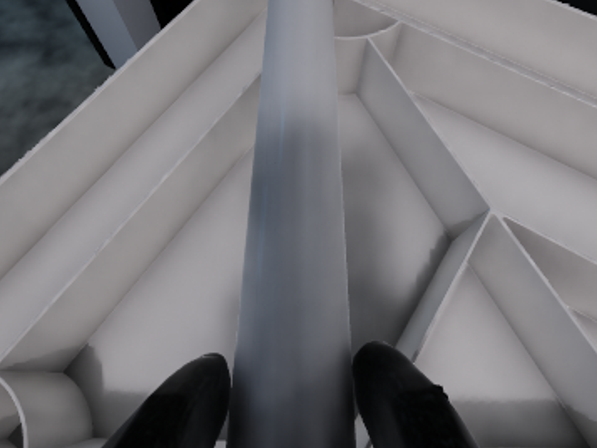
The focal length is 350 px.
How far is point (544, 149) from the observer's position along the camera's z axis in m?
0.191

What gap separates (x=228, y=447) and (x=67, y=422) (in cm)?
8.4

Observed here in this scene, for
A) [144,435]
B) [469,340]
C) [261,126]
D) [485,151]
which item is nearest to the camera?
[144,435]

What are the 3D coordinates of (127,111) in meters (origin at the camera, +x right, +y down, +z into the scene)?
(-0.086, -0.056, 0.185)

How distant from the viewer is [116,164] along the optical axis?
0.193 metres

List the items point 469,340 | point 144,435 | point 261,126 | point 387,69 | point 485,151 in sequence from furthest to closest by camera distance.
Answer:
point 485,151 > point 387,69 > point 469,340 > point 261,126 > point 144,435

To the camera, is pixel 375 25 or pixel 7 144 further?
pixel 7 144

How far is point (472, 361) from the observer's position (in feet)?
0.483

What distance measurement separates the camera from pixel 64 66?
4.162 ft

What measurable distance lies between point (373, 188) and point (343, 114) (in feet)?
0.164

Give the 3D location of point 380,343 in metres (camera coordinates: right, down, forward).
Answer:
(0.023, 0.033, 0.092)

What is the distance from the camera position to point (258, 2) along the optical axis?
0.235 metres

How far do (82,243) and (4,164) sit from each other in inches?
48.32

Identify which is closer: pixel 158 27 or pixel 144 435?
pixel 144 435

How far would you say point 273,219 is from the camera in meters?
0.102

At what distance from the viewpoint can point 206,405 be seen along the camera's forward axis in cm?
7.5

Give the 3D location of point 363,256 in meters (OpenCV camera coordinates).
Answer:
(0.032, 0.017, 0.169)

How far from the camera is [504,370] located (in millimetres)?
145

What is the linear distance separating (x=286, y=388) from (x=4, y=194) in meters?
0.148

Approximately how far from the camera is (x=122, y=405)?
14.1 centimetres

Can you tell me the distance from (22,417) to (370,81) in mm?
205

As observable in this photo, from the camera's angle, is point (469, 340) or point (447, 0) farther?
point (447, 0)

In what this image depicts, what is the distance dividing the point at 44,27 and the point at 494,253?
1.711m
